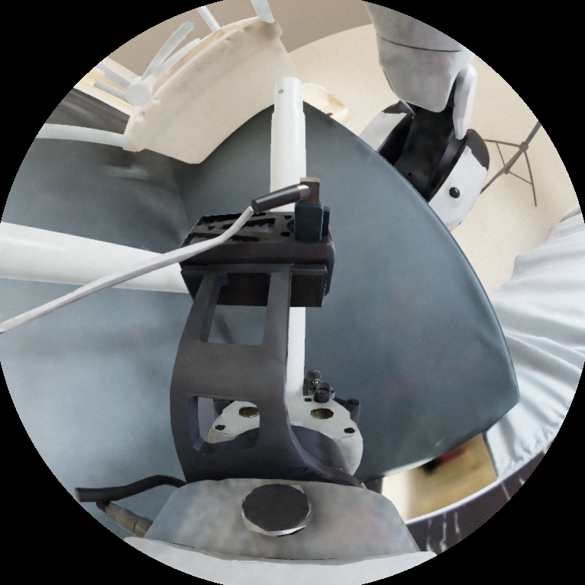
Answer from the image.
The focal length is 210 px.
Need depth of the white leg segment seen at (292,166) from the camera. 12.6 centimeters.
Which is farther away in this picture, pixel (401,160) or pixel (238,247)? Pixel (401,160).
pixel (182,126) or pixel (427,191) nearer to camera Pixel (182,126).
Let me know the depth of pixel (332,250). 7.7 centimeters.
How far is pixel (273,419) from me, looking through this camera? 4.4 centimeters.
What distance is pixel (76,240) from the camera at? 6.3 centimeters.
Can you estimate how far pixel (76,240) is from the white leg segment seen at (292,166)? 14.3 centimeters.
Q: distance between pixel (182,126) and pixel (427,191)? 104.9 centimeters.
